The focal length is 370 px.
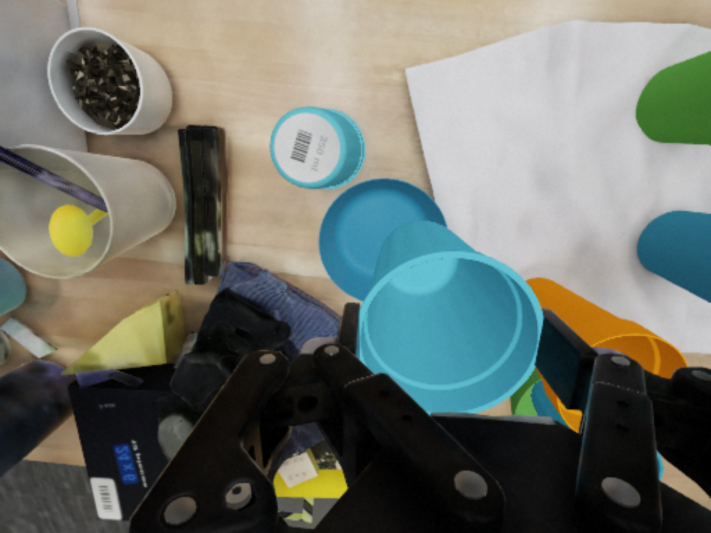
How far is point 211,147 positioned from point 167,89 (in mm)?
69

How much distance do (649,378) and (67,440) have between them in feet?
2.07

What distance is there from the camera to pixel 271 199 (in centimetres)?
38.1

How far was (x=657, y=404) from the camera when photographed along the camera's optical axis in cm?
10.2

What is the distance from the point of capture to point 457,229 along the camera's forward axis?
1.184 feet

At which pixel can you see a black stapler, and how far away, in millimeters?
(203, 236), 373 millimeters

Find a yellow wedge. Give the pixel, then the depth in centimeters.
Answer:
(159,344), 39.0 centimeters

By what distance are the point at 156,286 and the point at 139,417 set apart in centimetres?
14.2

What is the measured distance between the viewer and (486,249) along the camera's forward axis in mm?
382

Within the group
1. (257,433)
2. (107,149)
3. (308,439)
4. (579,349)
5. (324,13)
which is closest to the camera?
(257,433)

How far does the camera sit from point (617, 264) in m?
0.36

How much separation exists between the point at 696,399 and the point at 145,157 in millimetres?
436

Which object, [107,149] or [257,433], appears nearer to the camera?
[257,433]

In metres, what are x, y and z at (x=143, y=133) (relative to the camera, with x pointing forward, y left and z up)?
(0.363, 0.208, 0.130)

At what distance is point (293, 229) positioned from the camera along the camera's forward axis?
0.39 meters

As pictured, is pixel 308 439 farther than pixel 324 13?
Yes

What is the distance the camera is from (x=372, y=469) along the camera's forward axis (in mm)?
75

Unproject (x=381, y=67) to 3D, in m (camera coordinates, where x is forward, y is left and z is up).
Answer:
(0.341, -0.024, 0.184)

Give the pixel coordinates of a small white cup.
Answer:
[102, 65]

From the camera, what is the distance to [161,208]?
13.90 inches
